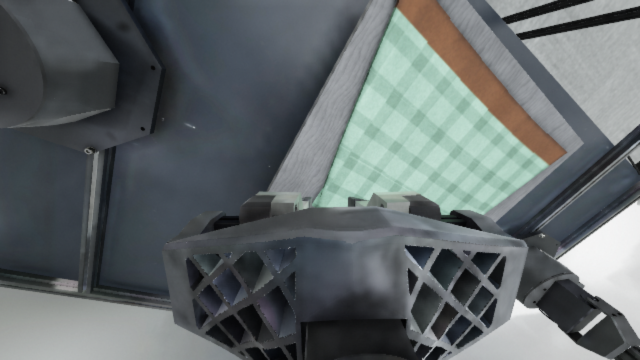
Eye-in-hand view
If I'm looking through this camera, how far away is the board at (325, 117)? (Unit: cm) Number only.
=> 21.9
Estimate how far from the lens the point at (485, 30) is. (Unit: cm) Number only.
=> 20.0
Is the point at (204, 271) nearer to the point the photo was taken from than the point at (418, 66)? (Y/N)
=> Y
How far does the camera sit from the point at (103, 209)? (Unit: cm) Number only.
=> 31.5
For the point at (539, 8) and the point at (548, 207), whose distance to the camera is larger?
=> point at (539, 8)
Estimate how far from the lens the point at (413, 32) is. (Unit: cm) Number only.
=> 18.9
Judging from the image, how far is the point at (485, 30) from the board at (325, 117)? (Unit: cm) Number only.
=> 18.9
